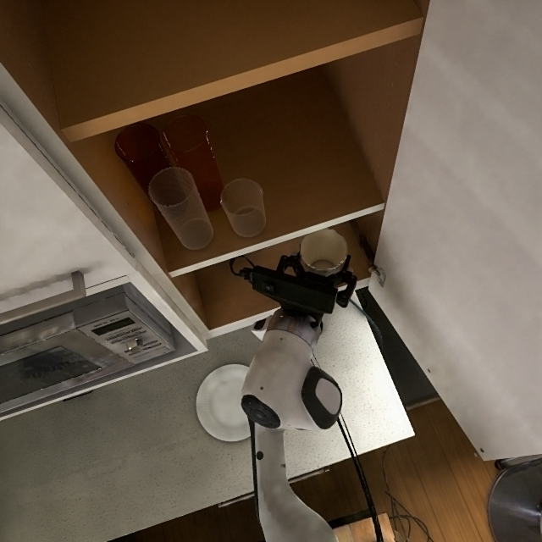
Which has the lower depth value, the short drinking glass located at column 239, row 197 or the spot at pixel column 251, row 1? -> spot at pixel column 251, row 1
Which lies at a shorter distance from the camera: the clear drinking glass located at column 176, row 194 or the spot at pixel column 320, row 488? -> clear drinking glass located at column 176, row 194
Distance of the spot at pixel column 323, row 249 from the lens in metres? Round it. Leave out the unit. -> 0.96
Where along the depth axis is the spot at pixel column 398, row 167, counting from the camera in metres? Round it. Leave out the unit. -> 0.62
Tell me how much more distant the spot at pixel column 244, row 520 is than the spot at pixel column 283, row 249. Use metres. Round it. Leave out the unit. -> 1.11
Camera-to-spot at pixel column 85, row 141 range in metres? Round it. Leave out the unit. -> 0.51
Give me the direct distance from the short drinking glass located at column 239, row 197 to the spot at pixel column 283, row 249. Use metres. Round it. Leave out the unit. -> 0.32
